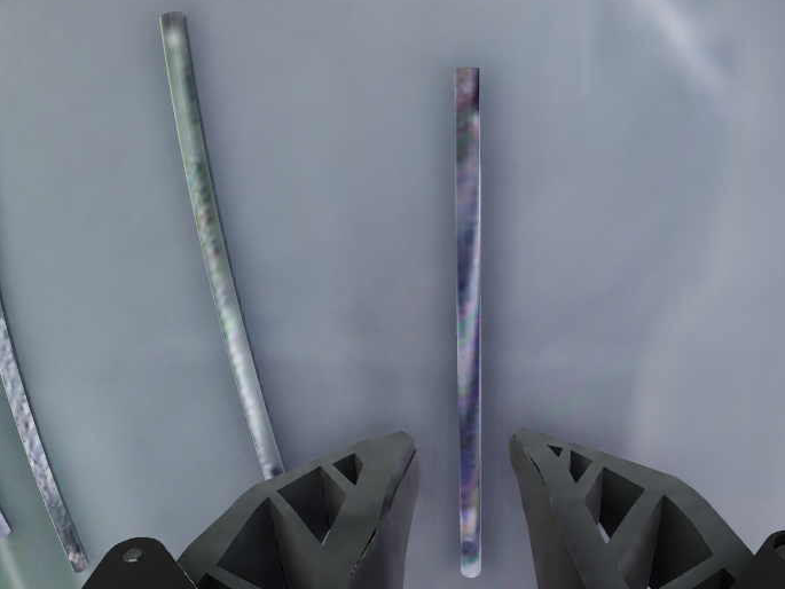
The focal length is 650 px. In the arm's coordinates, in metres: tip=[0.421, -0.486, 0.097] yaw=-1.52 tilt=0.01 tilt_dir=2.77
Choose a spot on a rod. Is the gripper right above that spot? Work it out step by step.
Rod: at (472, 478)
Spot straight below the gripper: (465, 429)
Offset right in the image ≈ 0.001 m
Offset up in the image ≈ -0.012 m
Image right, in the arm's axes = (cos(yaw), sin(yaw)) = (cos(-1.52), sin(-1.52)) = (0.051, -0.999)
Image up, in the arm's axes = (-sin(yaw), cos(yaw)) = (0.999, 0.051)
Move = offset right × image right + offset up × image up = 0.001 × (0.051, -0.999) + (-0.012) × (0.999, 0.051) = (-0.012, -0.002) m
Goal = tip + move = (0.421, -0.486) + (-0.012, -0.002) = (0.409, -0.488) m
Distance to move = √((-0.012)² + (-0.002)²) = 0.012 m
Lined up (within 0.02 m)? 0.012 < 0.02, so yes
